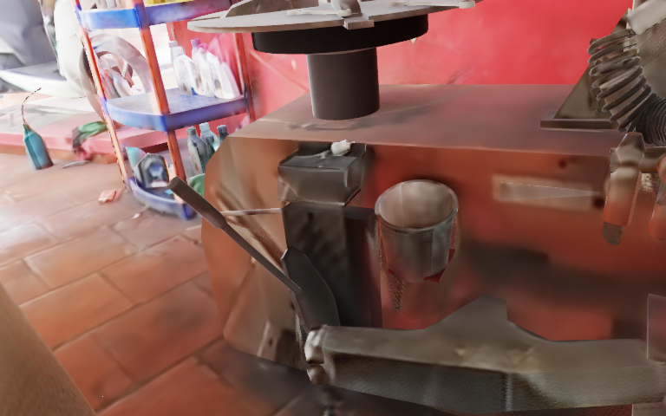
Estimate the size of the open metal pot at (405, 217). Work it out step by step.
Actual size ≈ 16.5 cm
Edge pixels: (416, 179), (416, 282)
Size in pixels = 282 - 179 = 103 px
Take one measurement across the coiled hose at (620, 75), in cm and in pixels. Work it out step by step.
Actual size ≈ 16.1 cm
Edge pixels: (603, 37), (651, 143)
Size in pixels = sqrt((651 - 603)^2 + (143 - 37)^2) = 116 px
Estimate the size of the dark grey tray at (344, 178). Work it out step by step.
Actual size ≈ 14.5 cm
Edge pixels: (277, 167), (362, 176)
Size in pixels = sqrt((362 - 277)^2 + (176 - 167)^2) = 85 px
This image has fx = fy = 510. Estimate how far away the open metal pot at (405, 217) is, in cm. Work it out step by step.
Distance from the camera = focal length * actual size / size in pixels = 510 * 16.5 / 103 = 81.7 cm
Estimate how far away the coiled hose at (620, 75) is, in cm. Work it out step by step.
Distance from the camera = focal length * actual size / size in pixels = 510 * 16.1 / 116 = 70.8 cm
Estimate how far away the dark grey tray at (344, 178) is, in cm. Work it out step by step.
Distance from the camera = focal length * actual size / size in pixels = 510 * 14.5 / 85 = 87.0 cm
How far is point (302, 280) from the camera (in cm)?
85.1
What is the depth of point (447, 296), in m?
0.919
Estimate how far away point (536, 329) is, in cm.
86.3
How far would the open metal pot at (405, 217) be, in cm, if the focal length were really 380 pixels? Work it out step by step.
Distance from the camera = focal length * actual size / size in pixels = 380 * 16.5 / 103 = 60.9 cm
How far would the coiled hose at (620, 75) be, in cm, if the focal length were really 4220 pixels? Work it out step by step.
Distance from the camera = focal length * actual size / size in pixels = 4220 * 16.1 / 116 = 585.7 cm
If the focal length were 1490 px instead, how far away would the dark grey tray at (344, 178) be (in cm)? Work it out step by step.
Distance from the camera = focal length * actual size / size in pixels = 1490 * 14.5 / 85 = 254.2 cm
